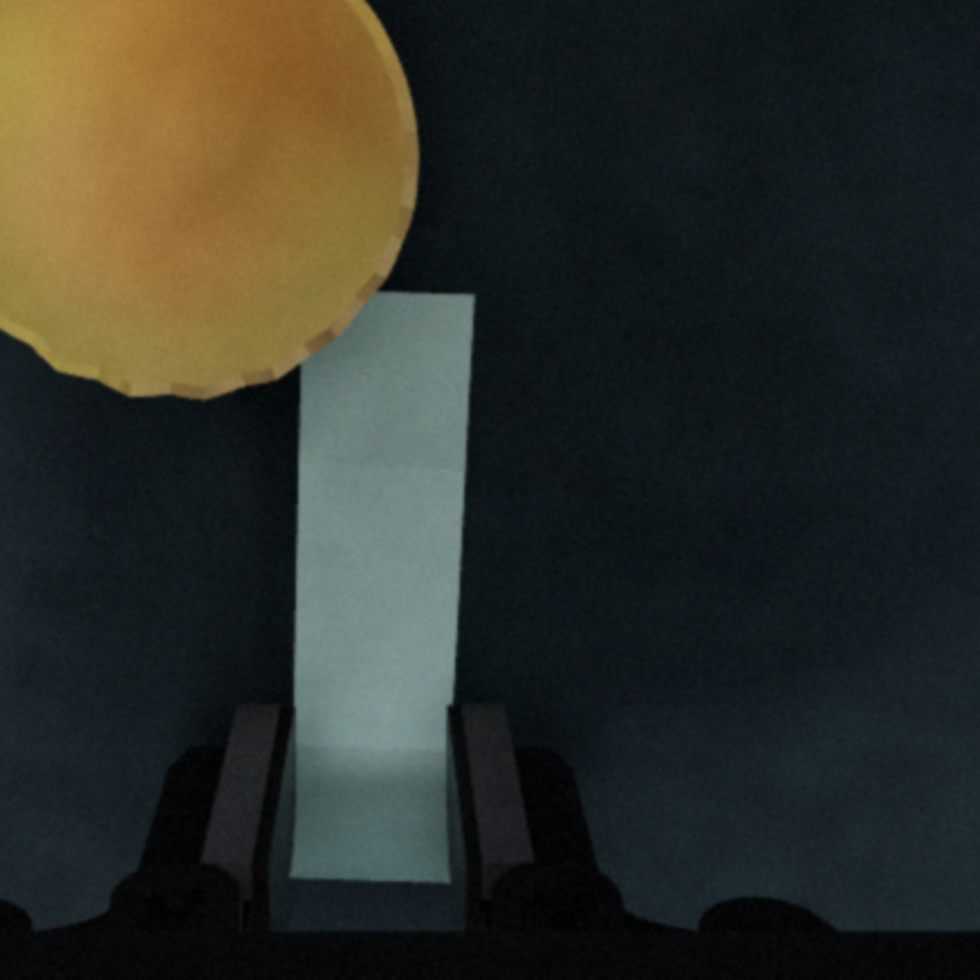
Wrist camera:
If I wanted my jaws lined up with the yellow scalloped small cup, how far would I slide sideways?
1.4 centimetres left
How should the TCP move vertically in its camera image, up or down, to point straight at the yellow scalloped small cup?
up
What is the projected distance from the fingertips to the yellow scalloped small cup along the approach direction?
about 0.6 centimetres
